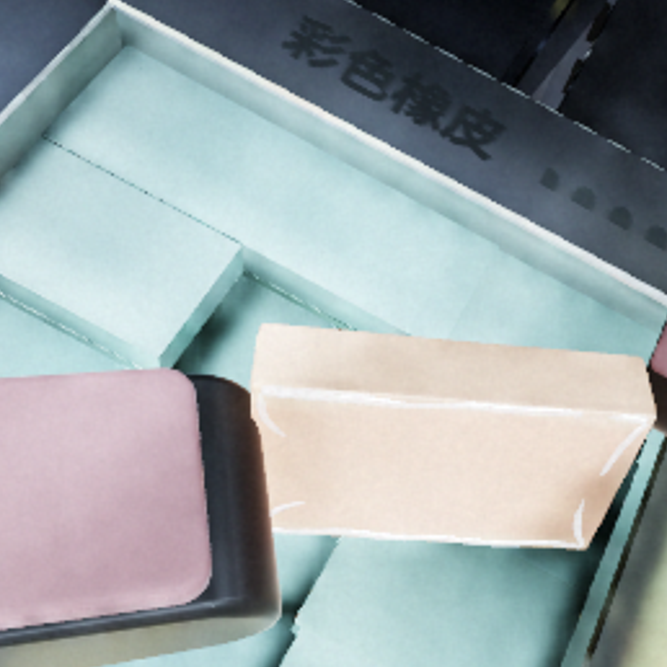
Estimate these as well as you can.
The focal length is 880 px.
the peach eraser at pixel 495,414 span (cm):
4.0
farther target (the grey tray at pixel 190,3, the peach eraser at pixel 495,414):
grey tray
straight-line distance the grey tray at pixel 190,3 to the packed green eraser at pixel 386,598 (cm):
11.8
